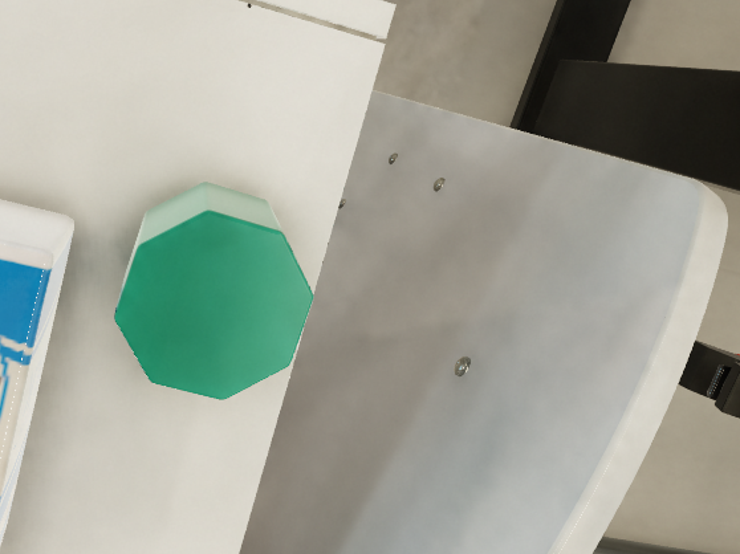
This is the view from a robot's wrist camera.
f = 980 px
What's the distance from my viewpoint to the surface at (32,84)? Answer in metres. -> 0.215
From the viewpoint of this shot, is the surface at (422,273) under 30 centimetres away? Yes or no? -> No
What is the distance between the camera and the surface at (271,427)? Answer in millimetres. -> 245
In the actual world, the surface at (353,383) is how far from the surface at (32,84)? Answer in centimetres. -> 19.1
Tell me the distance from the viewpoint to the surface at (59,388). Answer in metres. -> 0.233
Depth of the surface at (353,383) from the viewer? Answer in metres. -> 0.372
